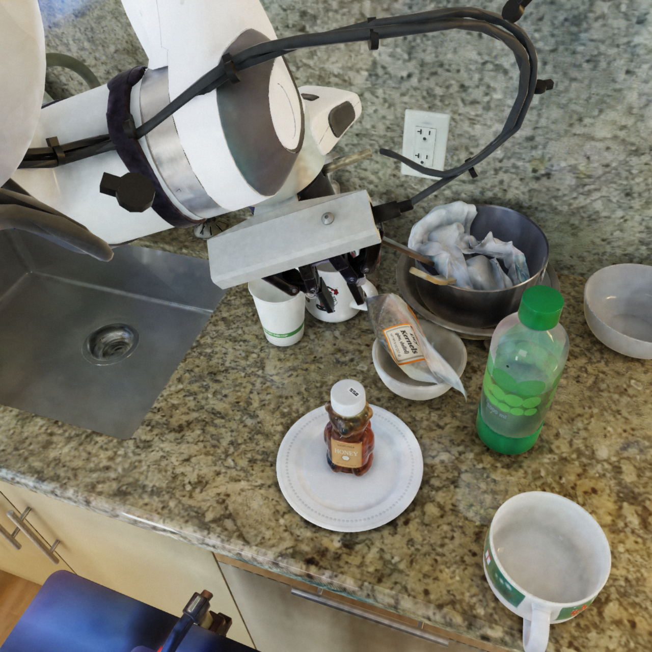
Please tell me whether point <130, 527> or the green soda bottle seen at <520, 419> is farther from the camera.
Looks like point <130, 527>.
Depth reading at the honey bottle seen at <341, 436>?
About 700mm from the camera.
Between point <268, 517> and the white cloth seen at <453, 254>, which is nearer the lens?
Point <268, 517>, it seems.
